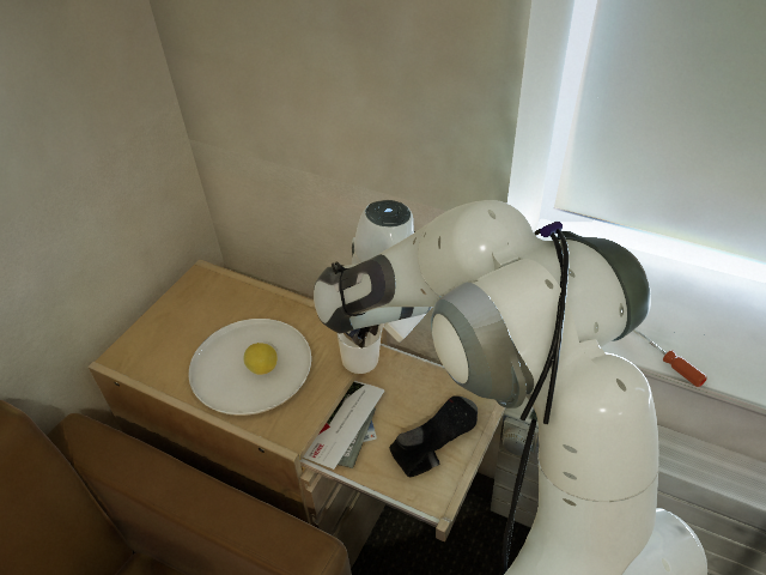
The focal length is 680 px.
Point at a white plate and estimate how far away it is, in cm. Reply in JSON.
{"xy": [220, 376], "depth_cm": 148.9}
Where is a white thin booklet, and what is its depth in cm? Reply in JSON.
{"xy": [351, 407], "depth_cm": 145.8}
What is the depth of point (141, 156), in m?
1.528
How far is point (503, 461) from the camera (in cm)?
167.0
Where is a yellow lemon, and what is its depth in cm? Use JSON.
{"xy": [260, 363], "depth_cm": 144.6}
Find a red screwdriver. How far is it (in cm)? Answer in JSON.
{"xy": [674, 359], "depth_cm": 138.6}
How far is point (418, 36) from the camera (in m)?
1.175
